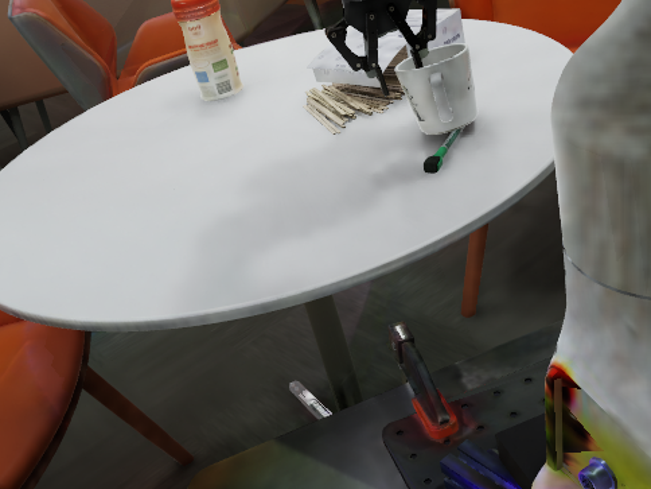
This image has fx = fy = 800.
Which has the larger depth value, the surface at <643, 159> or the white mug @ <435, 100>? white mug @ <435, 100>
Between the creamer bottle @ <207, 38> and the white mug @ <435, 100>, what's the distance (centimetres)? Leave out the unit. 47.4
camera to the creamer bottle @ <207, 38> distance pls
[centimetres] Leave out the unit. 128.0
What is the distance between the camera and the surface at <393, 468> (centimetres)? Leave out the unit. 55.2
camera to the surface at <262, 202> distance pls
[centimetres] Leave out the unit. 97.0
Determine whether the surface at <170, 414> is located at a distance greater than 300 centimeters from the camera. no
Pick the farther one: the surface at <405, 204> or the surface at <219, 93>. surface at <219, 93>
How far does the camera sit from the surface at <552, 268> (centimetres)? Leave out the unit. 198.4
